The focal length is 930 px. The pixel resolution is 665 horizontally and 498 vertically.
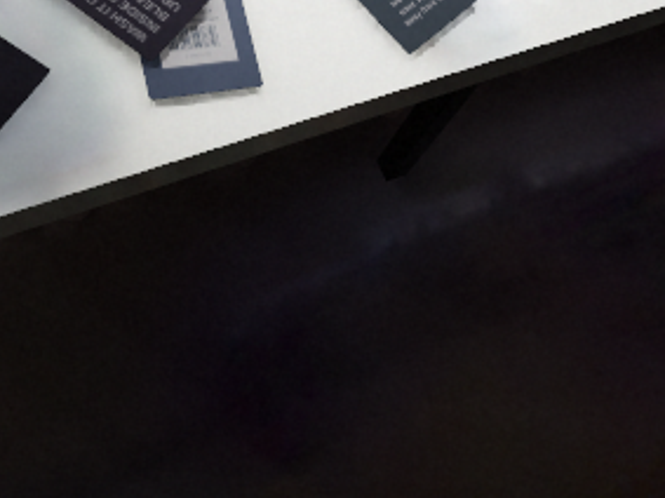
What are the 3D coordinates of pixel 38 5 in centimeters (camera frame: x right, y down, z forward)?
(-14.4, -12.1, 47.6)

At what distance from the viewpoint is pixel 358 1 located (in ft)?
1.69

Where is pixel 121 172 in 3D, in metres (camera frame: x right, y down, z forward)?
(-0.101, -0.037, 0.461)

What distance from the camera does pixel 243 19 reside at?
1.621ft

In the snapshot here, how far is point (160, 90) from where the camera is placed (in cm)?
47.4

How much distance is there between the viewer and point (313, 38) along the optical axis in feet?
1.65

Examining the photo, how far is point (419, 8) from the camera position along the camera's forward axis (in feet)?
1.70

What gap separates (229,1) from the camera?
0.49 metres

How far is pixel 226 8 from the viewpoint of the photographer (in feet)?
1.62

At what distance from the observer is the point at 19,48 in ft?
1.54

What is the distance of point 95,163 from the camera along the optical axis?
1.510ft
